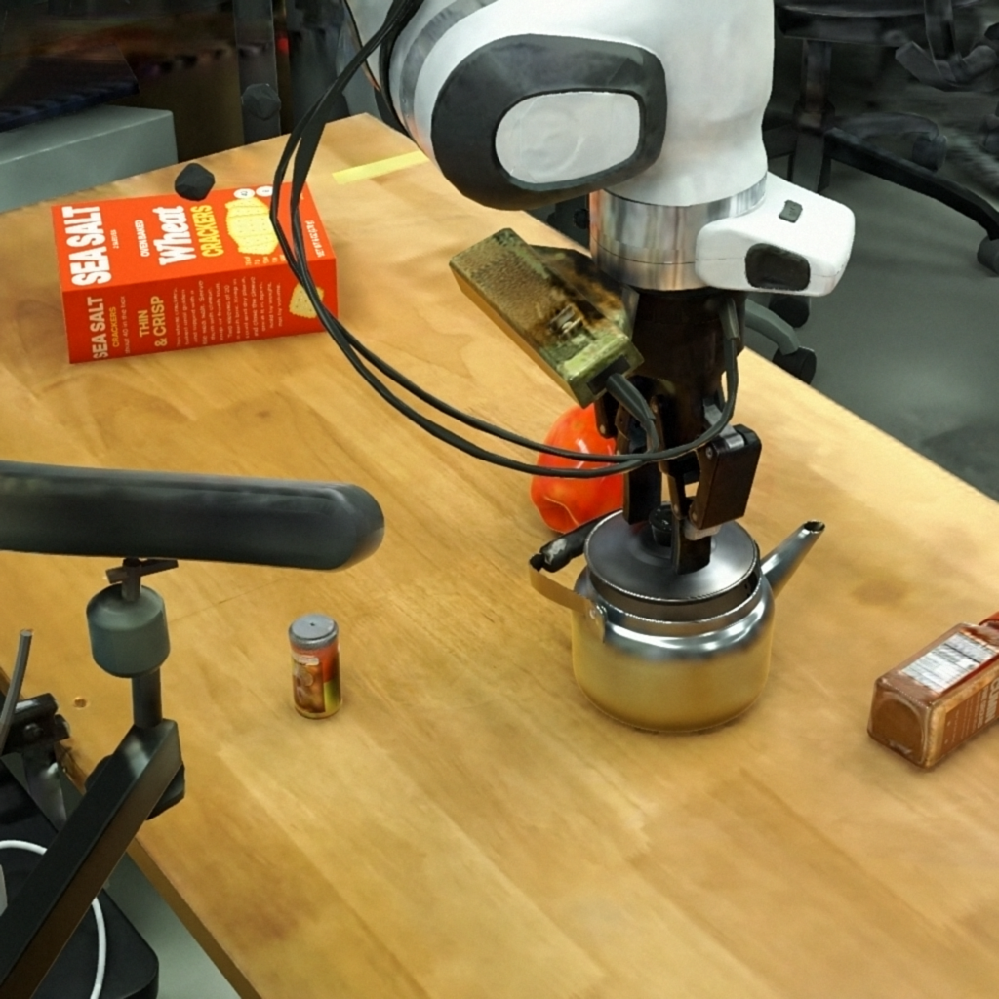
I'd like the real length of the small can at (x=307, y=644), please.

61 mm.

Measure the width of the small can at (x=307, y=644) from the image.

27 mm.

